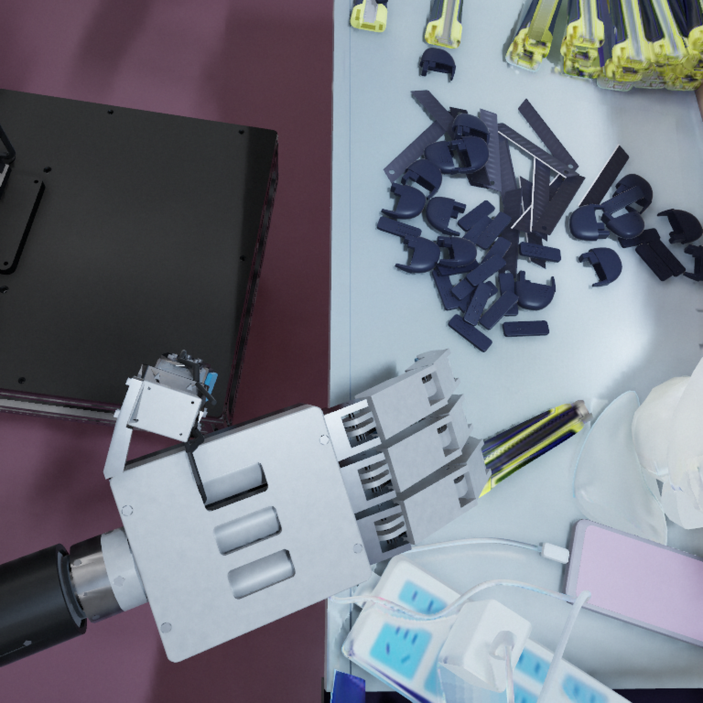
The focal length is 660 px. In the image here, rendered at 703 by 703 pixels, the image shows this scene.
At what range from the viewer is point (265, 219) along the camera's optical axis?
1161 millimetres

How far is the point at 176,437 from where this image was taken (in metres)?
0.324

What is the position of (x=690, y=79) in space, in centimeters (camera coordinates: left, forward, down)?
(-36.8, 71.2, -29.6)

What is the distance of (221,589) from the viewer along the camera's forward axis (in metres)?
0.337

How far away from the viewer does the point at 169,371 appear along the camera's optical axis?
0.375m

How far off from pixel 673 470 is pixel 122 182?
90.5cm

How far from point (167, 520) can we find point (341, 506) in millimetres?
91

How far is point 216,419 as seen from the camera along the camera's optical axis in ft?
3.053

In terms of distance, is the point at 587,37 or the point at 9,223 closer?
the point at 587,37

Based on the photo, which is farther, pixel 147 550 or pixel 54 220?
pixel 54 220

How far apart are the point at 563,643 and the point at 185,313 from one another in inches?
29.35

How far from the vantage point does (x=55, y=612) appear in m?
0.310

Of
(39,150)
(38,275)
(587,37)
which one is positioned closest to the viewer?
(587,37)

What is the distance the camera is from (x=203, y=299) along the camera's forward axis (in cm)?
98.5

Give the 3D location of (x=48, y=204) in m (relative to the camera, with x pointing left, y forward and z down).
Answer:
(0.472, 1.024, -0.229)

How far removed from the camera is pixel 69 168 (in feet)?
3.452

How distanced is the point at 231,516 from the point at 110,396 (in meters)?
0.638
